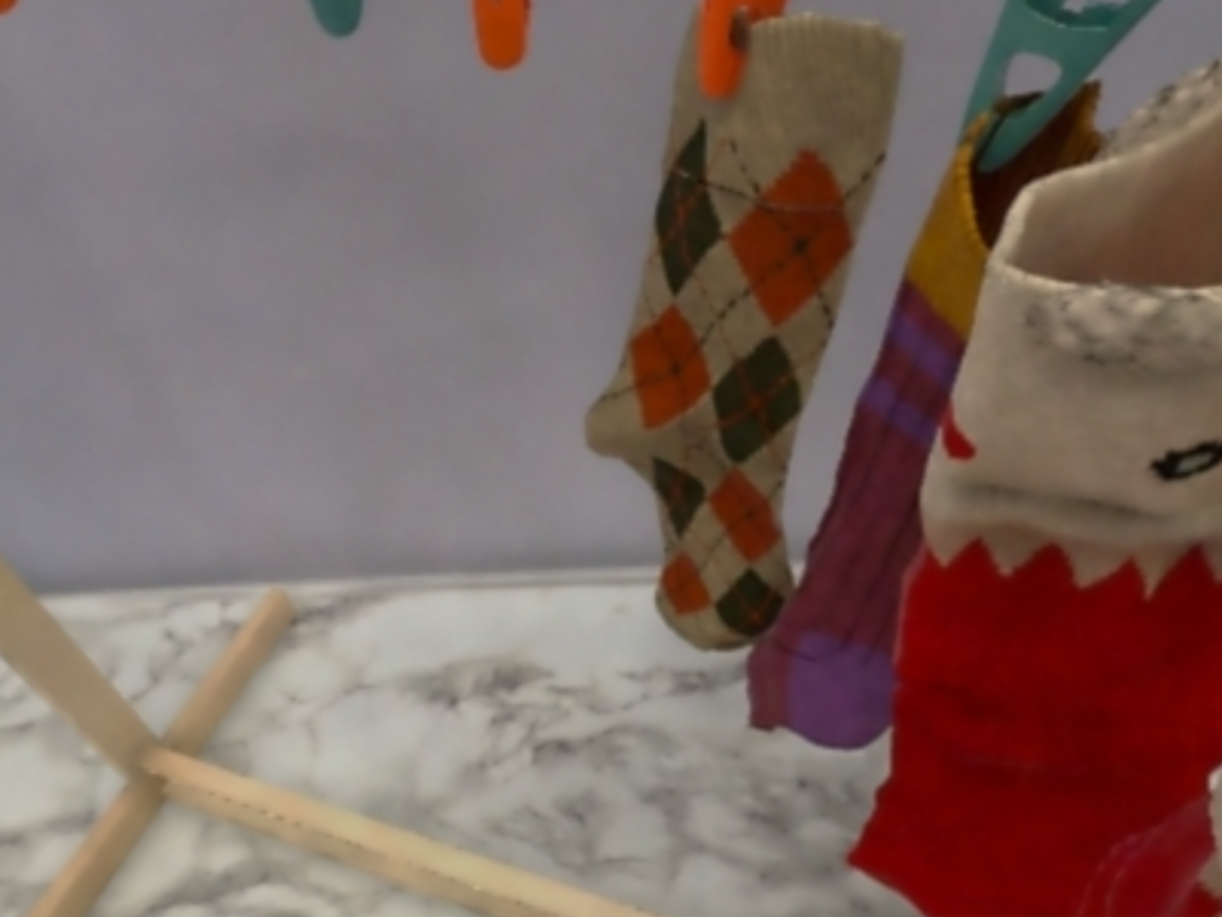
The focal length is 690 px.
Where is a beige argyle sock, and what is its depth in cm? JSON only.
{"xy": [754, 257], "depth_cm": 21.5}
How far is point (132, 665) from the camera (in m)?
0.491
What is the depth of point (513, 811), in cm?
38.4
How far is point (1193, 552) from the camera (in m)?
0.132
